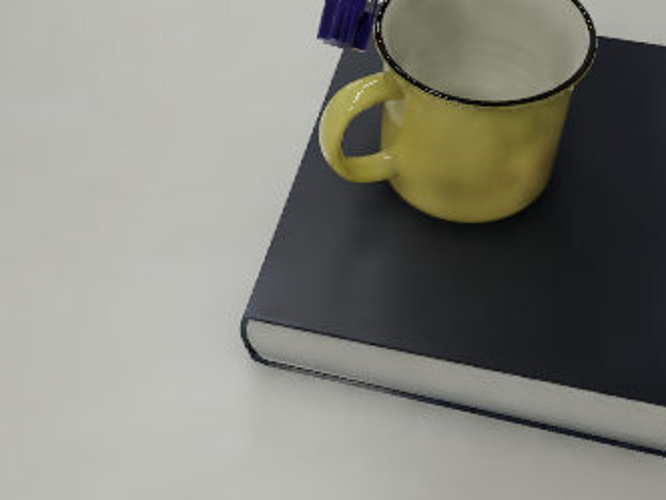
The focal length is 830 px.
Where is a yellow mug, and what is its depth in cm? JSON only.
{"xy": [518, 65], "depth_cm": 42.0}
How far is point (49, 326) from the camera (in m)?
0.43
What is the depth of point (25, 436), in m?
0.40
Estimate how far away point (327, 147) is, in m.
0.37
